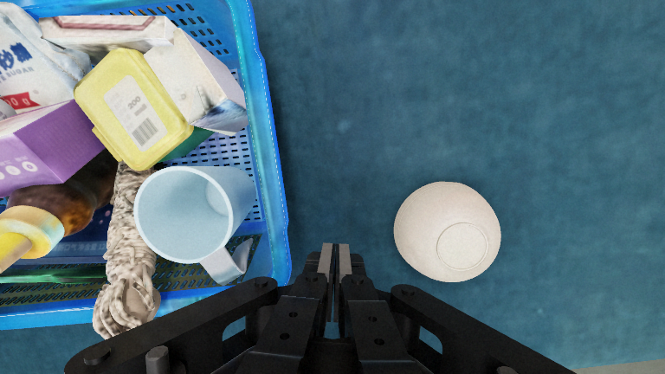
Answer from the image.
- the beige bowl at (465, 241) depth value: 284 millimeters
- the small white box at (213, 103) observed depth: 237 millimeters
- the point at (458, 211) depth from viewpoint: 284 millimeters
- how much farther the light blue cup at (213, 196) is than the point at (306, 315): 253 millimeters
- depth reading for the point at (310, 210): 341 millimeters
- the point at (346, 105) distance from viewpoint: 319 millimeters
- the point at (416, 19) distance to camera: 302 millimeters
